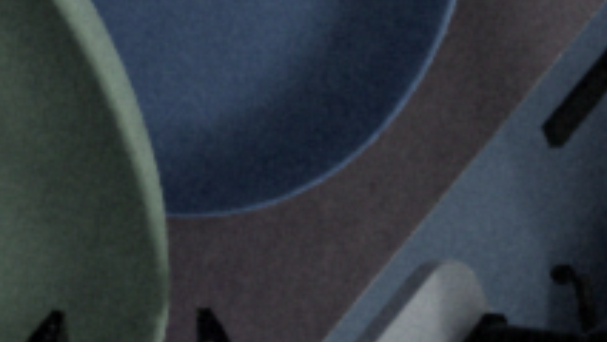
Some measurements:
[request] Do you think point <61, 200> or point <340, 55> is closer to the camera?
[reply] Point <61, 200>
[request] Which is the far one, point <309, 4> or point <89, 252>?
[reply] Point <309, 4>
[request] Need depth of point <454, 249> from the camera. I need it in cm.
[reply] Roughly 173.5 cm
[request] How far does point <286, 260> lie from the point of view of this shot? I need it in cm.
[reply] Roughly 37.9 cm
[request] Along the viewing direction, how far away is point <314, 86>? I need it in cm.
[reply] Roughly 24.7 cm
